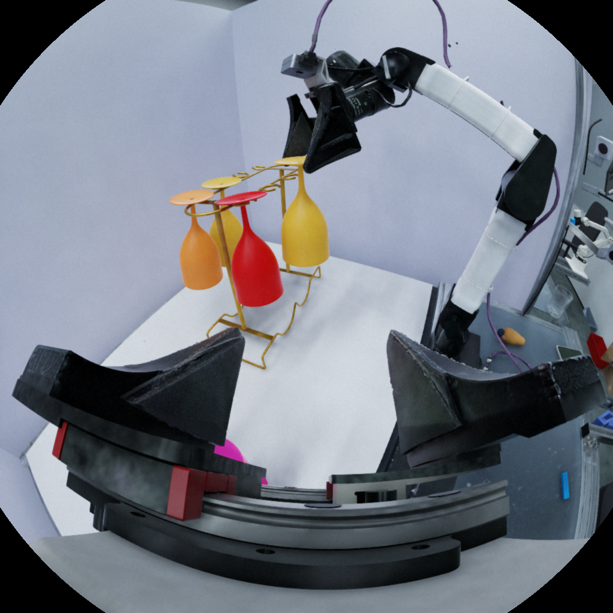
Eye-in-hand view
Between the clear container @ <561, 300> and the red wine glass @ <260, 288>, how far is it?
91.9 centimetres
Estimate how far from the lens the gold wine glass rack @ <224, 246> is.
40.0 centimetres
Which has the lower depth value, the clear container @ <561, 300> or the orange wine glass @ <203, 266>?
the orange wine glass
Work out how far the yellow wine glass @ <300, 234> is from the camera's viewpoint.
36.9 centimetres
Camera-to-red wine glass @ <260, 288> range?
37.6 centimetres
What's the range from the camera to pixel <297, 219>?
36.1 centimetres
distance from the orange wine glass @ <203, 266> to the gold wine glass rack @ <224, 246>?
5.2 centimetres
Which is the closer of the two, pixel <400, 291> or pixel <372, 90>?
pixel <372, 90>
